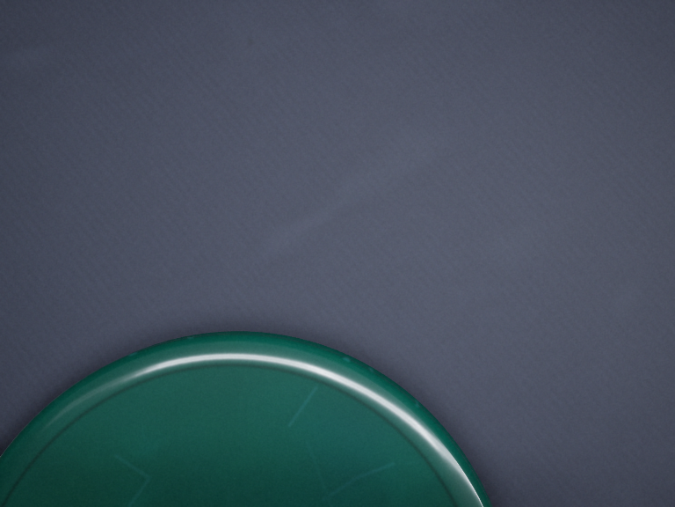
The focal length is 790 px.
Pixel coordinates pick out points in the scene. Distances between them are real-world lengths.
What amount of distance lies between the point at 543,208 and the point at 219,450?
0.067 m

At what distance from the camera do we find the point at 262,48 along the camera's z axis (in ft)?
0.461

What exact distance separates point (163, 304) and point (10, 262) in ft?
0.089

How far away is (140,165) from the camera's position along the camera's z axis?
13.7 centimetres

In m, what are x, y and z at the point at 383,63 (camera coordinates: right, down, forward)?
(0.008, -0.033, 0.140)

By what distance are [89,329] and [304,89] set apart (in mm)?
55

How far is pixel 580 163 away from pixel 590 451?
48 mm

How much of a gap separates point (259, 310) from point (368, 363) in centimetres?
2.0

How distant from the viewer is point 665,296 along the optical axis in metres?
0.133

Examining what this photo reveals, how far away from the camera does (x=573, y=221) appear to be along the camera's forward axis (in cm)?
13.5

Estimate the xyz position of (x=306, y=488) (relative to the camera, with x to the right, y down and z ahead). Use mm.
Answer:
(-5, 36, 122)

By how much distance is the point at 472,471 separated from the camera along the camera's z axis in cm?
12.2

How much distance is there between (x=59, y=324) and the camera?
0.435 ft

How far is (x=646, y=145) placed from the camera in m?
0.137

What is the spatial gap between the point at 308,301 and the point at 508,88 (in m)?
0.051

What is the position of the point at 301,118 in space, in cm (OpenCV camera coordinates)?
(-0.6, -2.4, 13.8)

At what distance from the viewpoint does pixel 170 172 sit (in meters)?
0.137

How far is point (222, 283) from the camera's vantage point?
0.134 metres
